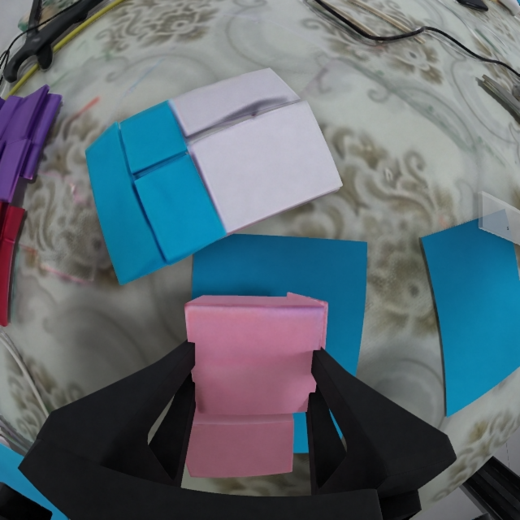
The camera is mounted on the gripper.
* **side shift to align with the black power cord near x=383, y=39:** 10.6cm to the right.
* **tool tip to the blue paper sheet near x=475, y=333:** 17.3cm.
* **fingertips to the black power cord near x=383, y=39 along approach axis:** 13.4cm.
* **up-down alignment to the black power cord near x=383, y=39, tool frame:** 19.3cm up.
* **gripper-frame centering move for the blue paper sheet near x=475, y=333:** 16.8cm to the right and 3.1cm down.
